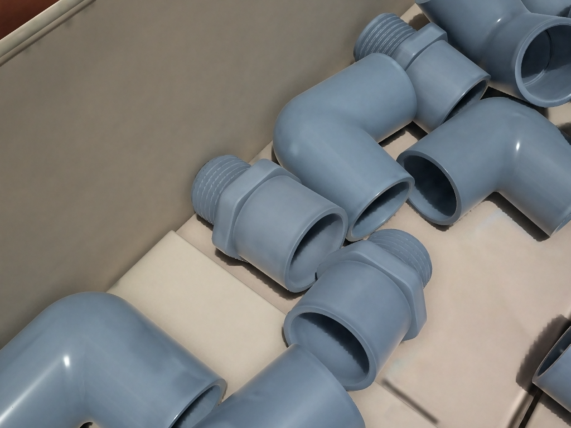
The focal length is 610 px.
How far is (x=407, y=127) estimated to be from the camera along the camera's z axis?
0.689ft

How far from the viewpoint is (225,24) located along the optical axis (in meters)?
0.143

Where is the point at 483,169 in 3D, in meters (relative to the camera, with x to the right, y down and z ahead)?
(0.056, -0.013, 0.174)

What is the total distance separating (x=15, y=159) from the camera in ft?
0.369

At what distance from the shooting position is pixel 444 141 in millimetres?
176

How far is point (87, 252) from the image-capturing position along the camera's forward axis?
152 millimetres

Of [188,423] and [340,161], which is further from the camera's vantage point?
[340,161]

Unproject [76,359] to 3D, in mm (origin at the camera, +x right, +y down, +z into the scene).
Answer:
(-46, 32, 135)

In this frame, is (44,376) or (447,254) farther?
(447,254)

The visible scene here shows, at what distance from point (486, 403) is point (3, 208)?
0.128m

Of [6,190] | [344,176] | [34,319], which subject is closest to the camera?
[6,190]

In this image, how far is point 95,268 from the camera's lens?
0.525 feet

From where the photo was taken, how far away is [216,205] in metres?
0.169

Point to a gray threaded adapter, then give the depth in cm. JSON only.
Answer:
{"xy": [276, 241], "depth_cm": 15.4}

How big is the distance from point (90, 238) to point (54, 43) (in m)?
0.058

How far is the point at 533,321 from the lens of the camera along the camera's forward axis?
0.176 m

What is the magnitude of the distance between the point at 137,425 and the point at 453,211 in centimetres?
10.9

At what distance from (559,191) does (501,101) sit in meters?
0.033

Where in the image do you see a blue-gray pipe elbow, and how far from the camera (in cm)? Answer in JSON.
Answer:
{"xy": [494, 147], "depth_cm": 17.6}
